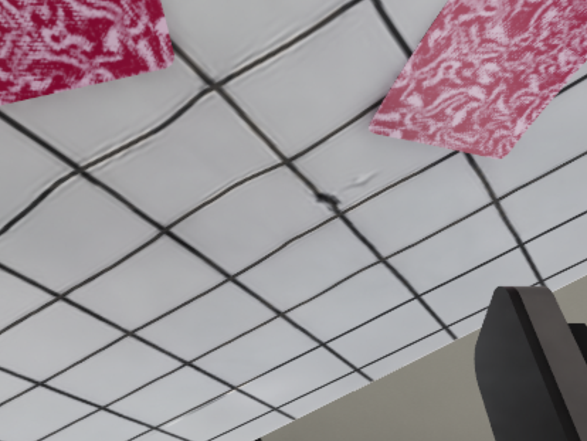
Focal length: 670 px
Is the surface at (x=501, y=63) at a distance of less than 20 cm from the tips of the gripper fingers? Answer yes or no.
Yes
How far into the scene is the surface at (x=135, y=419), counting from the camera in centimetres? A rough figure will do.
31 cm
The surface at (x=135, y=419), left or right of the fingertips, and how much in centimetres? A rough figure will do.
5 cm to the left
